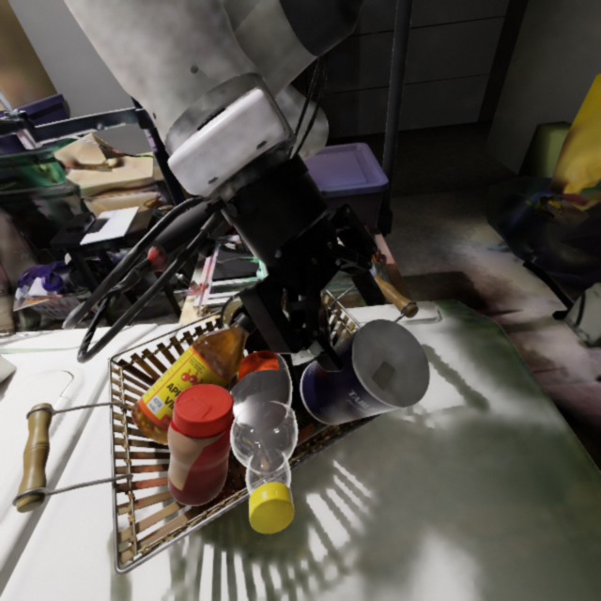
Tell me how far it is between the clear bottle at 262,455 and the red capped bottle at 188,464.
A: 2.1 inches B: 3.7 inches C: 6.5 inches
B
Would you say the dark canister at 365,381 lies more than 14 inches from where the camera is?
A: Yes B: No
B
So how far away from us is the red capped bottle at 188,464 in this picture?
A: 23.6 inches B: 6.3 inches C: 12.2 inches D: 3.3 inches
C
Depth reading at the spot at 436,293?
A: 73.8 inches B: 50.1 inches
A
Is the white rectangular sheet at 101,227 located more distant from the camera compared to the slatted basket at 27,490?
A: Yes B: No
A
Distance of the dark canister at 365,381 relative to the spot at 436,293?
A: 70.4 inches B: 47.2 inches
A
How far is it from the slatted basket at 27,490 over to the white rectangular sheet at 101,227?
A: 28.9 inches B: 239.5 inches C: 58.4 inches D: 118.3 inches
C
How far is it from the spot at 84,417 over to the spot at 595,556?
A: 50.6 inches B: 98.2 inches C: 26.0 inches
C
